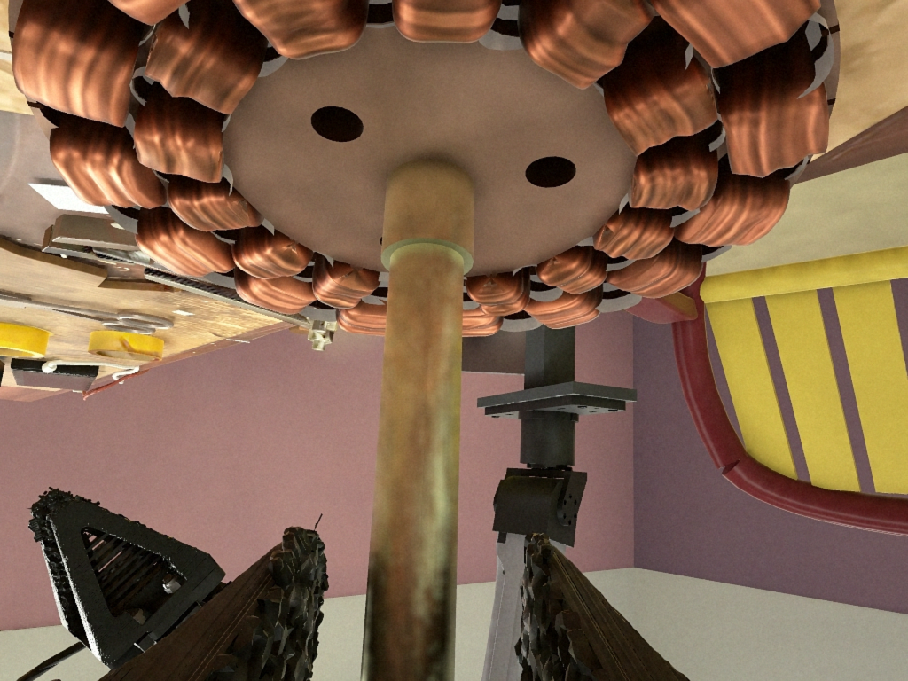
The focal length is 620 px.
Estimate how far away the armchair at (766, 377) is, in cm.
70.4
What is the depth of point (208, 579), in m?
0.342
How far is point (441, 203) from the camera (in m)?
0.107
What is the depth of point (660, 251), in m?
0.130
